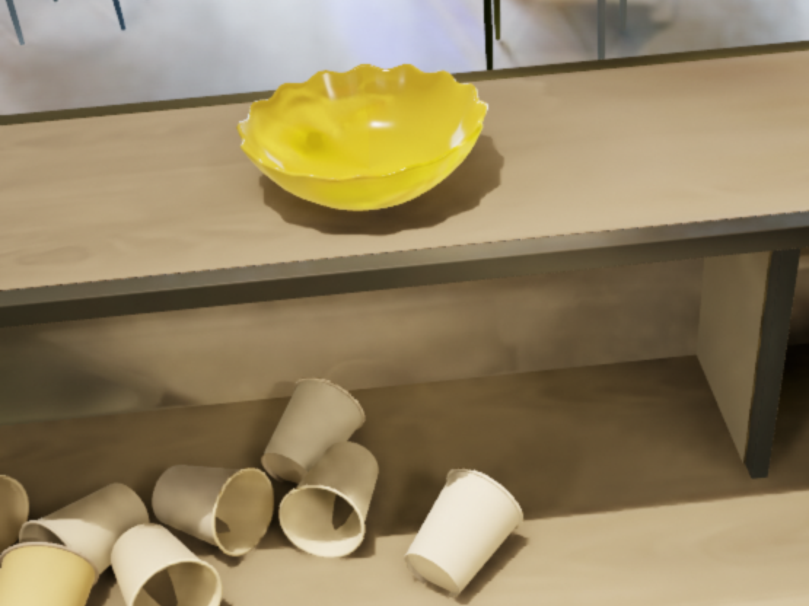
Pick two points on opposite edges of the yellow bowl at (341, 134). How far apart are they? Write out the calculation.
True size ≈ 18.6 cm
Opposite edges: (240, 136), (477, 136)
Size in pixels = 477 - 240 = 237 px
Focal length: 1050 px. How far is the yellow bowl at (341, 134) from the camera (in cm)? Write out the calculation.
Distance from the camera = focal length · true size / size in pixels = 1050 · 18.6 / 237 = 82.4 cm
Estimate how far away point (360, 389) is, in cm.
108.3
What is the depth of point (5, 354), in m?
1.02
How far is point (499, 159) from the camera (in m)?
0.85
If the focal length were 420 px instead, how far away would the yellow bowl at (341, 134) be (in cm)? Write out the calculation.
Distance from the camera = focal length · true size / size in pixels = 420 · 18.6 / 237 = 33.0 cm
